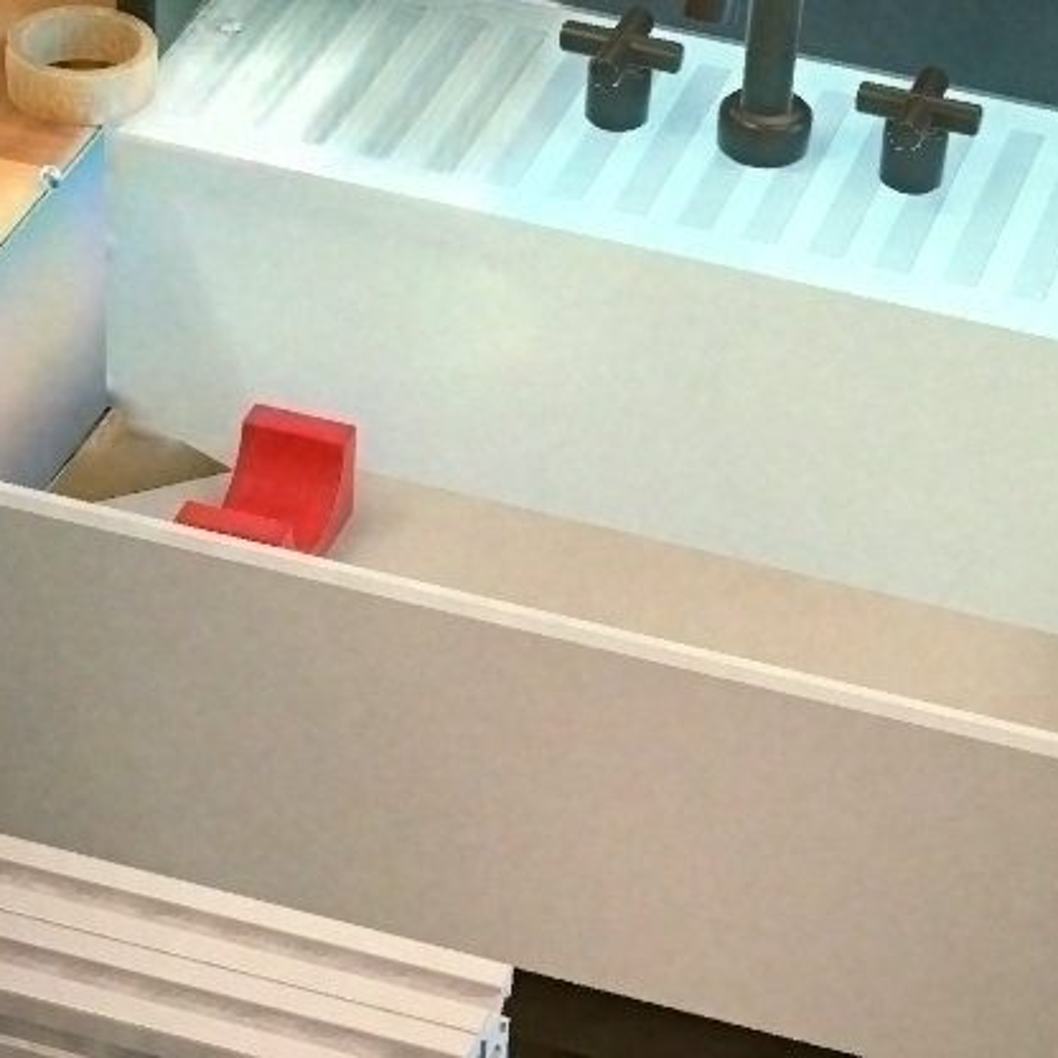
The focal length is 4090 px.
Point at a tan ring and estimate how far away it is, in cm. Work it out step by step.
Location: (44, 41)
Edge pixels: (5, 64), (157, 64)
Apparent span = 157 - 5 = 152 px
Physical span ≈ 4.1 cm
Depth = focal length * physical span / apparent span = 4090 * 4.1 / 152 = 110.3 cm
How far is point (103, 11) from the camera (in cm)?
112.8
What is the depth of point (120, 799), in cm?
100.6
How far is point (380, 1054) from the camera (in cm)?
73.6
